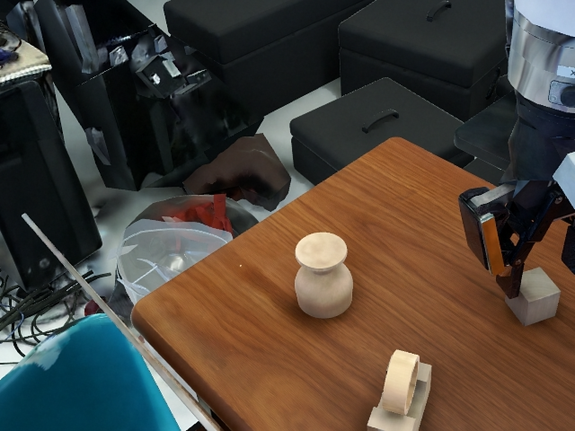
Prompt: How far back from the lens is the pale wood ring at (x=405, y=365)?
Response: 17.8 in

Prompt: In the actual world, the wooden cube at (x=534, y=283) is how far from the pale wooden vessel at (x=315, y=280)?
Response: 6.7 in

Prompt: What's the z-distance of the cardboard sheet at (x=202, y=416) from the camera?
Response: 13.0 in

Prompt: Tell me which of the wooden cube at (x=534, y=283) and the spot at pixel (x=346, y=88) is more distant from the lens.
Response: the spot at pixel (x=346, y=88)

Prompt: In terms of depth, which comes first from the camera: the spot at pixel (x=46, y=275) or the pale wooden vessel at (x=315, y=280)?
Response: the pale wooden vessel at (x=315, y=280)

